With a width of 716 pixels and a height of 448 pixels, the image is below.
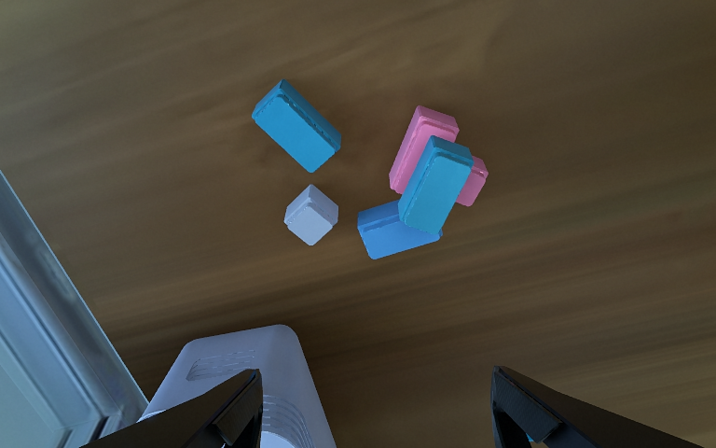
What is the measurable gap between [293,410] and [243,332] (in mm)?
75

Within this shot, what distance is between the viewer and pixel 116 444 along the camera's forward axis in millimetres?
117

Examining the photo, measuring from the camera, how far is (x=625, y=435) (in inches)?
4.79

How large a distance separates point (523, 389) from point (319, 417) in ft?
0.743

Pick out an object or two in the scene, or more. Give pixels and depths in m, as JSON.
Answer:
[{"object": "pink toy block", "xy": [436, 123], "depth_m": 0.285}, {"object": "turquoise toy block", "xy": [436, 178], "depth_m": 0.272}, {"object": "white toy block", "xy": [305, 223], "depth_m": 0.306}]

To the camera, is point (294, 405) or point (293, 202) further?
point (293, 202)

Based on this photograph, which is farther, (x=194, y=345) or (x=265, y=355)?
(x=194, y=345)

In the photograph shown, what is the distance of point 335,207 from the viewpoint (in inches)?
12.59

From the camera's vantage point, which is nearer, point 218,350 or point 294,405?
point 294,405

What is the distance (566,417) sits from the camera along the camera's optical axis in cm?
13.3

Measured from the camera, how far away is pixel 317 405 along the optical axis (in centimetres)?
36.9

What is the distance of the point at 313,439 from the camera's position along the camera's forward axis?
0.321 meters

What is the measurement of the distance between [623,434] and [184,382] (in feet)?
0.822

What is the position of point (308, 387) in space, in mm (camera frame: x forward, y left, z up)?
(349, 28, -93)

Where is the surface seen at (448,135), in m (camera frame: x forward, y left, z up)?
(0.283, -0.042, 0.041)

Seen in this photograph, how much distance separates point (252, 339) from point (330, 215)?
0.093 meters

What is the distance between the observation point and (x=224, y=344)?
350 mm

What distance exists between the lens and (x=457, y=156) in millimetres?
272
